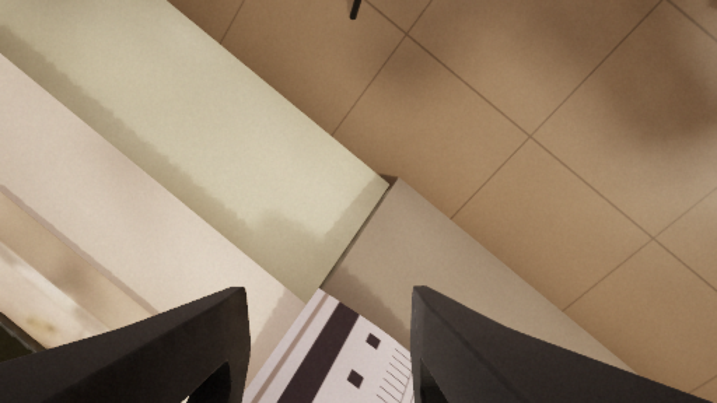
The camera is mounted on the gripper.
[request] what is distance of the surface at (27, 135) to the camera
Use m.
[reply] It's about 0.477 metres away.
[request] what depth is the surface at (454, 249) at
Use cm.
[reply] 93.9 centimetres or so.
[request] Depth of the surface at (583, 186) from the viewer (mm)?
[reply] Approximately 947 millimetres.
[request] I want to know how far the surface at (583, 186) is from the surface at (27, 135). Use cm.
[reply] Just about 87.4 centimetres.
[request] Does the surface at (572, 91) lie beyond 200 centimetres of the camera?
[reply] No.
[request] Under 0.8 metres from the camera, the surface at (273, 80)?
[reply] No.
